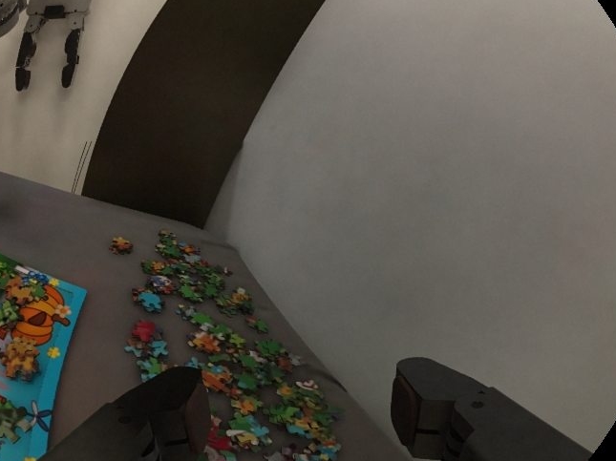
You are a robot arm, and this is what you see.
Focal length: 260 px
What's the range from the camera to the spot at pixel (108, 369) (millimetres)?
Close to 163 millimetres.
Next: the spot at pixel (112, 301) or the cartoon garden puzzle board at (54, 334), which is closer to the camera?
I'd say the cartoon garden puzzle board at (54, 334).
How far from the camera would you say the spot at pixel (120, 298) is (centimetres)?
25.1 centimetres, roughly.
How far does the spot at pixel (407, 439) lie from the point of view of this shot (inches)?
It's about 3.2 inches away.
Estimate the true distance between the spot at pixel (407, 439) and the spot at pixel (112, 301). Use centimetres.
Straight line: 31.4 centimetres.
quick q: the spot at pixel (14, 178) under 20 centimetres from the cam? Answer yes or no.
No.
